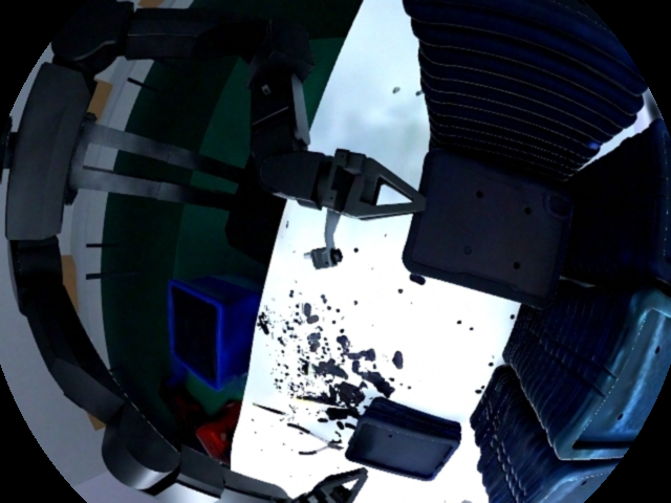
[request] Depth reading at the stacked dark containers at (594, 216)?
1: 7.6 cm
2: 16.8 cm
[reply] 2
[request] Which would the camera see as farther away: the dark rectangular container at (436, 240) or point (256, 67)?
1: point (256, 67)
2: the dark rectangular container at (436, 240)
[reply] 1
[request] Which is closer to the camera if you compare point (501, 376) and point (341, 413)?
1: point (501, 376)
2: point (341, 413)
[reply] 1
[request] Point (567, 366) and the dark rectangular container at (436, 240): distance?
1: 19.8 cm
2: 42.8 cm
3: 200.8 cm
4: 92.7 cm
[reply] 1
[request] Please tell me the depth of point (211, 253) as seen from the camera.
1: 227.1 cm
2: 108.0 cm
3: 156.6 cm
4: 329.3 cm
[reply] 3
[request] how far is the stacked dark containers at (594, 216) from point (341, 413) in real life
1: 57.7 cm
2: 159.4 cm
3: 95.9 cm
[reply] 1
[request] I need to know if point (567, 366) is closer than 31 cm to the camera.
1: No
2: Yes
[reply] 2
